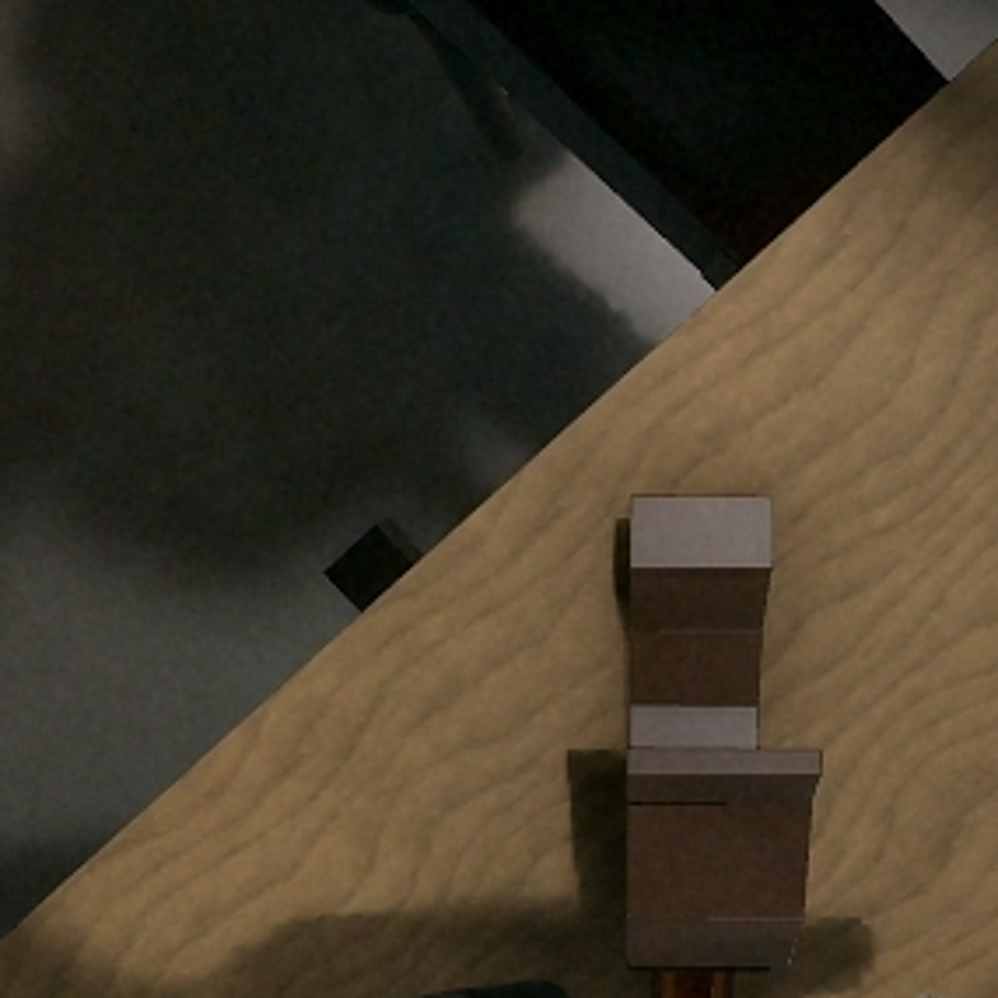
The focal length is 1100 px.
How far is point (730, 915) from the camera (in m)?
0.14
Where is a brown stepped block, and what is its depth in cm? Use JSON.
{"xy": [688, 688], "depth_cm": 18.5}
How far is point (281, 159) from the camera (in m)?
0.88
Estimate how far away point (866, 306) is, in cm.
17.9
